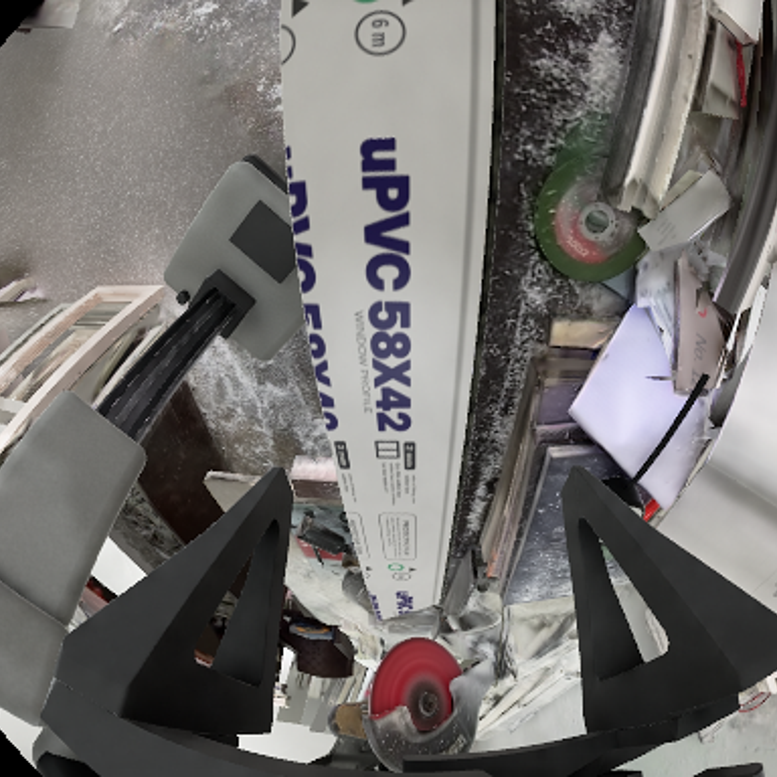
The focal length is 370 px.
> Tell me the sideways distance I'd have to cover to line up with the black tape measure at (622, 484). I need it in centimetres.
right: 15.2 centimetres
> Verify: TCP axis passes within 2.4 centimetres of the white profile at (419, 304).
no
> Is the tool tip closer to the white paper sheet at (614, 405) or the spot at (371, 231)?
the spot at (371, 231)
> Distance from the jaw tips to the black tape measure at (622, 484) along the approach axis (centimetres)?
approx. 8.4 centimetres
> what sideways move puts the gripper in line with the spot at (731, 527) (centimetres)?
right: 25.6 centimetres
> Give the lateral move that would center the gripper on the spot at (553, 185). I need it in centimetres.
right: 7.9 centimetres
